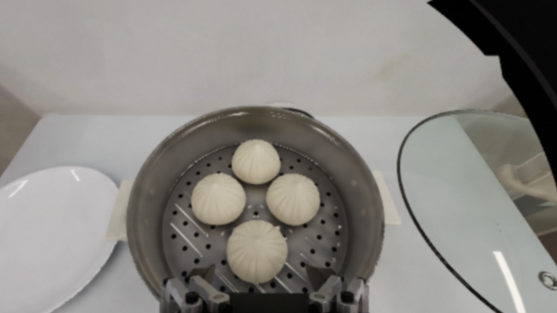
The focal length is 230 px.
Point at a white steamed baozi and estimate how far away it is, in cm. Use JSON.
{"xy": [286, 193], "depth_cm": 30.2}
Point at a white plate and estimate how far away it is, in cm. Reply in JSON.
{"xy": [31, 242], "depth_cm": 43.8}
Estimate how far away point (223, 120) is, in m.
0.353
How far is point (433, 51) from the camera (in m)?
0.517
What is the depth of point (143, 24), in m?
0.457
